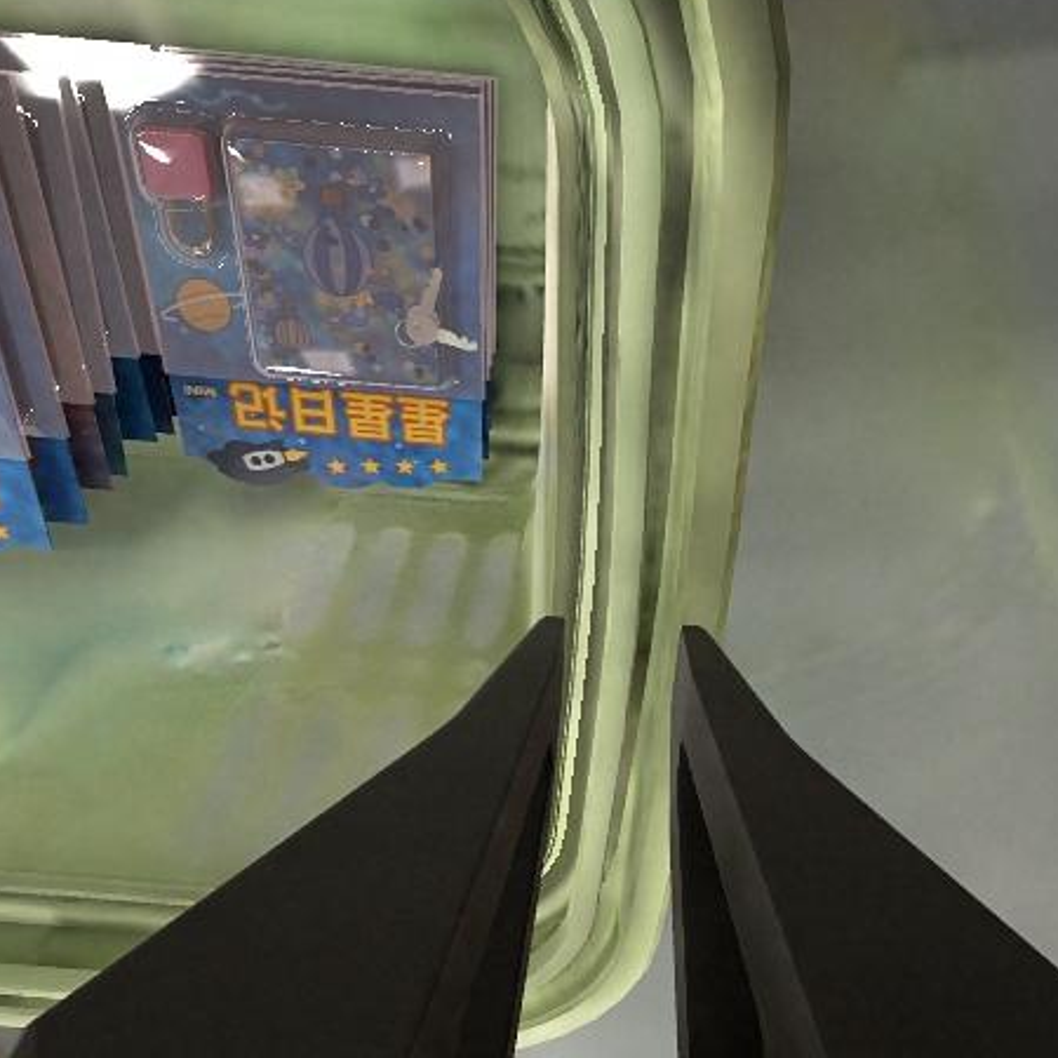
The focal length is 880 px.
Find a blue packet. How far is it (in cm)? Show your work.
Location: (299, 330)
Edges: (291, 78), (291, 479)
Apparent span = 479 - 78 = 401 px
Physical span ≈ 12.0 cm
Distance from the camera = focal length * physical span / apparent span = 880 * 12.0 / 401 = 26.3 cm
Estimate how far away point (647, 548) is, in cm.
14.1
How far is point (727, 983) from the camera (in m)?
0.091
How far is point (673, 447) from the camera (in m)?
0.129
